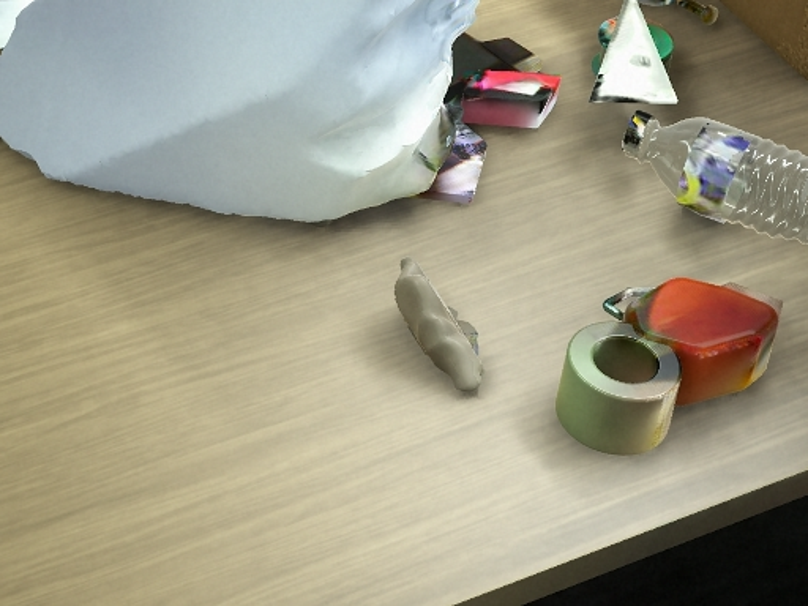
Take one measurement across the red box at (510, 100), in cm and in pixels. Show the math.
True size ≈ 4.2 cm
Opposite edges: (509, 126), (512, 71)
Apparent size = √((512 − 509)² + (126 − 71)²) = 55 px
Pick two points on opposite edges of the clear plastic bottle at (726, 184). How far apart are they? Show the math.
True size ≈ 6.8 cm
Opposite edges: (714, 220), (745, 132)
Apparent size = √((745 − 714)² + (220 − 132)²) = 93 px
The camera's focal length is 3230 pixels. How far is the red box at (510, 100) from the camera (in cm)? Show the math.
Depth = focal length × true size ÷ apparent size = 3230 × 4.2 ÷ 55 = 246.7 cm
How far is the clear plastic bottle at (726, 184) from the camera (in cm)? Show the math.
Depth = focal length × true size ÷ apparent size = 3230 × 6.8 ÷ 93 = 236.2 cm
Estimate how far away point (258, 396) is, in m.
2.191
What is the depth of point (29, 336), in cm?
220.5
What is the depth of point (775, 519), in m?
3.172
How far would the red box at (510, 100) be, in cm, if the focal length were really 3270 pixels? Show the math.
Depth = focal length × true size ÷ apparent size = 3270 × 4.2 ÷ 55 = 249.7 cm
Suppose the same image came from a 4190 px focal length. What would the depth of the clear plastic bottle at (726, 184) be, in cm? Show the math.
Depth = focal length × true size ÷ apparent size = 4190 × 6.8 ÷ 93 = 306.4 cm
